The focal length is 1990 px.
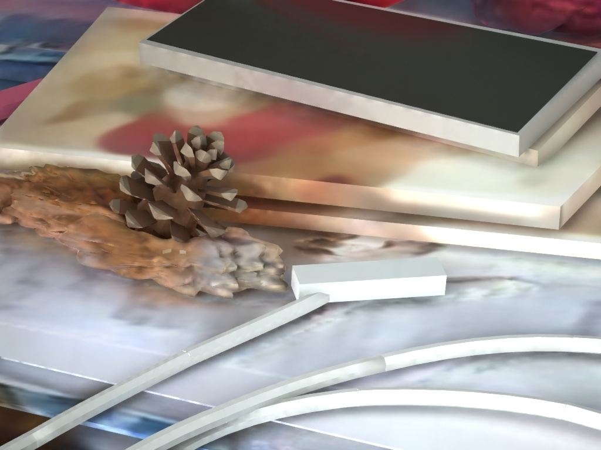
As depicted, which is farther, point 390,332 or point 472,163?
point 472,163

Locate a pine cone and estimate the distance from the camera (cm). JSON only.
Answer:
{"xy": [168, 195], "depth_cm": 61.5}

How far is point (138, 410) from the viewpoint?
550 mm

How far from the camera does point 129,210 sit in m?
0.614

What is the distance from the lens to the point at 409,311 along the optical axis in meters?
0.601

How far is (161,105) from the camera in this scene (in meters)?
0.700

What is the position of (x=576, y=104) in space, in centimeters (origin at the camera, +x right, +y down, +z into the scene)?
(9.4, -4.1, 67.8)

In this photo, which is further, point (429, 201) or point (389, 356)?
point (429, 201)

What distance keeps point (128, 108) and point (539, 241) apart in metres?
0.158

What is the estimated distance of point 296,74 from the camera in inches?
27.00

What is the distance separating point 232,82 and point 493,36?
9.4 centimetres

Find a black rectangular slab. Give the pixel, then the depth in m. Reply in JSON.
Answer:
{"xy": [425, 73], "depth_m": 0.684}

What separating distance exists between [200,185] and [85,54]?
0.483 feet

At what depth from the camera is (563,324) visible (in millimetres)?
596

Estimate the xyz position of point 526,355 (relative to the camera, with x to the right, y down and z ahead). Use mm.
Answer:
(66, 38, 578)

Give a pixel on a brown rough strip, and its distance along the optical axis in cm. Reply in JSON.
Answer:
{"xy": [95, 233], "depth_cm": 61.4}

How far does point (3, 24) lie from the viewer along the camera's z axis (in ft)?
2.742

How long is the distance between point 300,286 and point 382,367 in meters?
0.045

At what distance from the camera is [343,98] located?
26.57 inches

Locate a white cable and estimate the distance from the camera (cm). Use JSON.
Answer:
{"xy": [222, 419], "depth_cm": 52.9}

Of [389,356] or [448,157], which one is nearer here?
[389,356]
